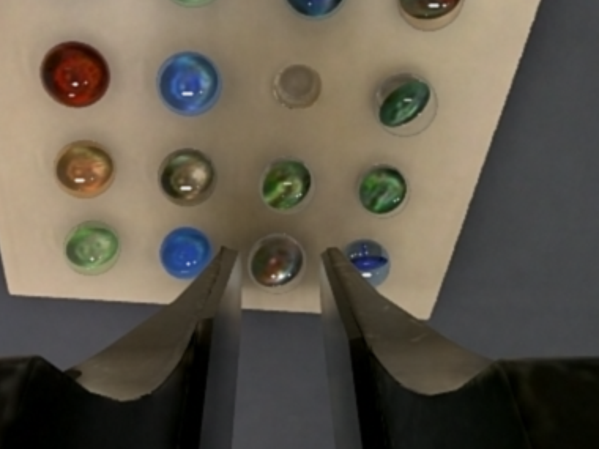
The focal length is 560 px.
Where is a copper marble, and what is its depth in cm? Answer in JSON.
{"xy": [79, 172], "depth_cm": 12.8}
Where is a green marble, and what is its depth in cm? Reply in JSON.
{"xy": [416, 104], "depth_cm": 12.1}
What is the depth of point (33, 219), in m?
0.148
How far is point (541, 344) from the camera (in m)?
0.193
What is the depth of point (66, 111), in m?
0.132
